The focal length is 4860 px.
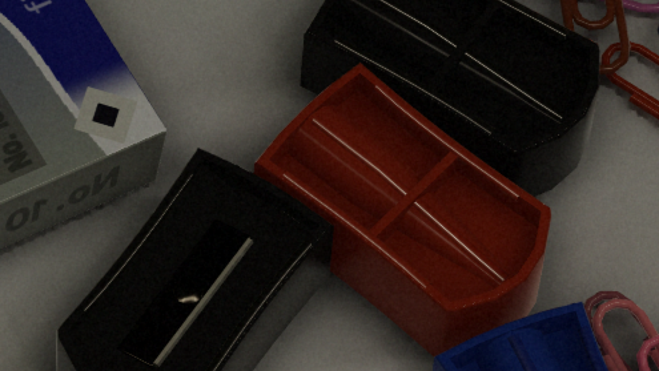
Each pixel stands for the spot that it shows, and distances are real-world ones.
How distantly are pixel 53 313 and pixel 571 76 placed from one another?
0.236 feet

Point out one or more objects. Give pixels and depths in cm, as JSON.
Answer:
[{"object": "black sharpener", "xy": [176, 277], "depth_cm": 59.4}]

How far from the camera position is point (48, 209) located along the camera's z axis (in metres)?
0.604

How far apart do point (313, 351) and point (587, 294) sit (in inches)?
1.40

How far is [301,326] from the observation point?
605mm

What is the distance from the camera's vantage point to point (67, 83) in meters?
0.605

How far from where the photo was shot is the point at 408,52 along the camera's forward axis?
2.011 ft

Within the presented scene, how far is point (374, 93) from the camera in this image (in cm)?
60.9

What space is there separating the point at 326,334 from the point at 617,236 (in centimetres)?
4.0

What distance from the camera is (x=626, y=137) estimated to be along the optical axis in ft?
2.039

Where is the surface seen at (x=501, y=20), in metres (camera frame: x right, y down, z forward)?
(0.022, -0.021, 0.618)

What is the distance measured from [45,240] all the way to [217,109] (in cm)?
2.9

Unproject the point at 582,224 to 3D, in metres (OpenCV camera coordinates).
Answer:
(0.032, 0.005, 0.615)

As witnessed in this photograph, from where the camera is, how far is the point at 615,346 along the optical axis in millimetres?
606

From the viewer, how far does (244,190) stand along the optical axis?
60.1 centimetres
